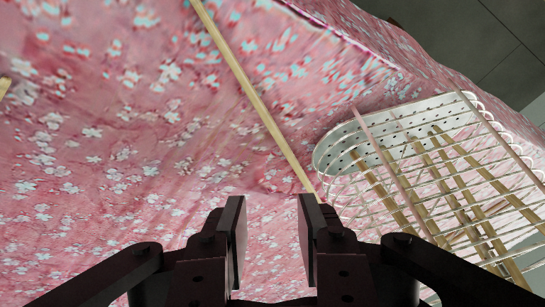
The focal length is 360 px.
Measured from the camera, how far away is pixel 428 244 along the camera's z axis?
4.05 inches

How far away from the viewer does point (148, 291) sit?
103 mm

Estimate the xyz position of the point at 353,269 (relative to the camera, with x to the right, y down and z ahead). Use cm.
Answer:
(1.8, 2.6, 8.3)

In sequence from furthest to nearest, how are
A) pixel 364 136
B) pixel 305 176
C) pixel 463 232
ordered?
pixel 463 232, pixel 305 176, pixel 364 136

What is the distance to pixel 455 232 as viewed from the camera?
0.769ft

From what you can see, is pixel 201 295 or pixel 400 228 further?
pixel 400 228

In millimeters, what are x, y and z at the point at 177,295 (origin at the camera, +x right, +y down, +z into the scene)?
(-20, 30, 76)

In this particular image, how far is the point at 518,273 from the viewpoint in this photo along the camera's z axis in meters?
0.27

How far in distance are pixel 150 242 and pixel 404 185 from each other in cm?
24.2

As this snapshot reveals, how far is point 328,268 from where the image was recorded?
0.274 ft

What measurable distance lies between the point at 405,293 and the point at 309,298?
3.5cm

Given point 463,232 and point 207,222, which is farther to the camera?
point 463,232

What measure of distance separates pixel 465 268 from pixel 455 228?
0.15 meters

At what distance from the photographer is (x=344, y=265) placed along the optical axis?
3.32 inches

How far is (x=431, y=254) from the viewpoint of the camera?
9.8 cm

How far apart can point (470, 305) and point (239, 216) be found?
77mm

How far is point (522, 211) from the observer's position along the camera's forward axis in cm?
27.0
